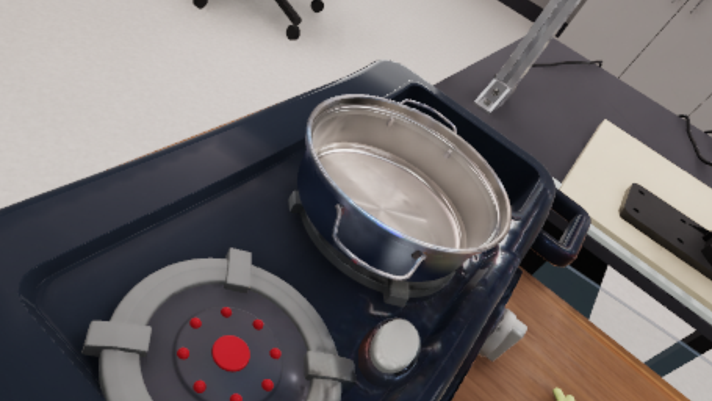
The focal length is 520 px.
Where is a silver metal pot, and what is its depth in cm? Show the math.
Location: (421, 226)
Edges: (319, 103), (462, 264)
Span in pixels = √((462 − 319)² + (264 − 103)²) = 215 px
Real span ≈ 9.6 cm
Distance from the camera = focal length × real span ÷ span in pixels = 520 × 9.6 ÷ 215 = 23.2 cm
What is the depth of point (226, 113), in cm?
152.7
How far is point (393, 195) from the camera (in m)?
0.259
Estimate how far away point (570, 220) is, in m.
0.346
